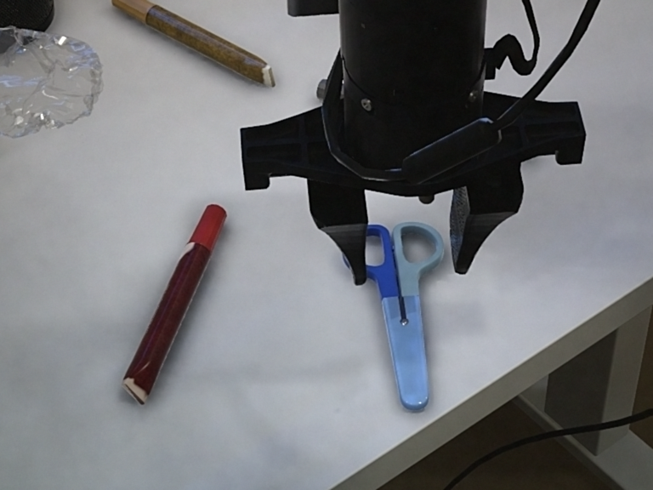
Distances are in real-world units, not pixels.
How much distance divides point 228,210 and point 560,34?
0.249 meters

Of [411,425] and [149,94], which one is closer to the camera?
[411,425]

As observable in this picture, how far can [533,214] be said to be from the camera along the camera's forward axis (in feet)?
2.664

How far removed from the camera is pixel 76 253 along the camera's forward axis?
79.9 cm

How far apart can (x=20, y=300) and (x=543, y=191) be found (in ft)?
0.939

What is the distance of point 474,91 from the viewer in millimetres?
590

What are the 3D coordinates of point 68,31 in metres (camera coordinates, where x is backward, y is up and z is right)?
(-0.937, 0.133, -0.160)

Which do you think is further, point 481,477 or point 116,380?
point 481,477

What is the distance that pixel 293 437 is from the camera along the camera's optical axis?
2.326 feet

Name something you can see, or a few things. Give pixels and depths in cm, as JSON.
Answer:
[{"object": "brown tube", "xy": [157, 18], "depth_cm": 92.3}, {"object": "blue scissors", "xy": [409, 273], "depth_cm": 77.2}, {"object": "dark red tube", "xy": [155, 334], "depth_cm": 73.7}, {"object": "clear plastic sheet", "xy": [15, 73], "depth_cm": 87.7}]

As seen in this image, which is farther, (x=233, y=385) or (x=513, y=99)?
(x=233, y=385)

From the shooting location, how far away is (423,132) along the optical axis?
0.594 metres

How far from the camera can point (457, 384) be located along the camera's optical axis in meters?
0.729

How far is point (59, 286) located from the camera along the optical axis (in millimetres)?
782

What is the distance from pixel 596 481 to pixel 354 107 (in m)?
1.073

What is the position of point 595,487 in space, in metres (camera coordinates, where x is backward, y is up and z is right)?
(-1.588, -0.256, 0.284)

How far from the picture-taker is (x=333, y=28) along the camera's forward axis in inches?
36.75

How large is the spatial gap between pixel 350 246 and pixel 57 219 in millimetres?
219
